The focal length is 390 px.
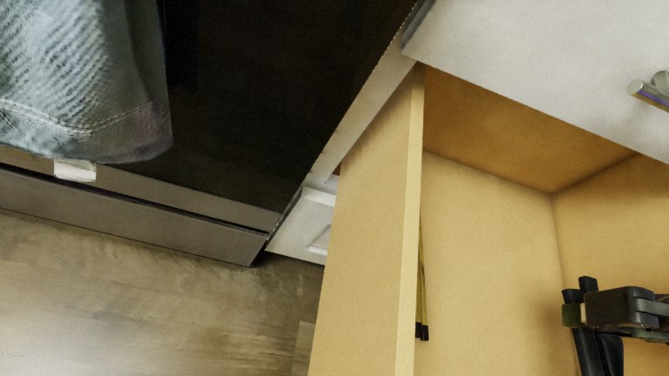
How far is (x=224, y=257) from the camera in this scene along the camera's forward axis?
0.83 metres

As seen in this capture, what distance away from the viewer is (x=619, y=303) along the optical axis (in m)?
0.29

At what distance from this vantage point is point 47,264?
2.516ft

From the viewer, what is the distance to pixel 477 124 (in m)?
0.53

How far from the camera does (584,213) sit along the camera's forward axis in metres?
0.58

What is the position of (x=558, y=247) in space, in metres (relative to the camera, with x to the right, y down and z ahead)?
(0.352, 0.094, 0.606)

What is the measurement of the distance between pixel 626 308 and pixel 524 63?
0.20m

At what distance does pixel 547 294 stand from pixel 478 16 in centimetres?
44.5

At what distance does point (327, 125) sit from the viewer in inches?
15.33

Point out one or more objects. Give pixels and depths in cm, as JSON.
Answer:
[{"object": "chopstick", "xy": [421, 264], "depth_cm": 50.0}]

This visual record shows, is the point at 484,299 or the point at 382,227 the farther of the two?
the point at 484,299

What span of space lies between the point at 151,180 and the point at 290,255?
34.7 cm

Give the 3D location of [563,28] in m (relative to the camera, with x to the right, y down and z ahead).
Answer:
(0.166, -0.116, 0.279)

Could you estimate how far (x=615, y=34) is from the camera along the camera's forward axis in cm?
27.8

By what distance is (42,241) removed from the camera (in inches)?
30.70

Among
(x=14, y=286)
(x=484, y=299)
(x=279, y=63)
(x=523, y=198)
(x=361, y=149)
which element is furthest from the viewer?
(x=14, y=286)

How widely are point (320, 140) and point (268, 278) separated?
1.890 feet

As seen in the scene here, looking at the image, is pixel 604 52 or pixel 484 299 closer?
pixel 604 52
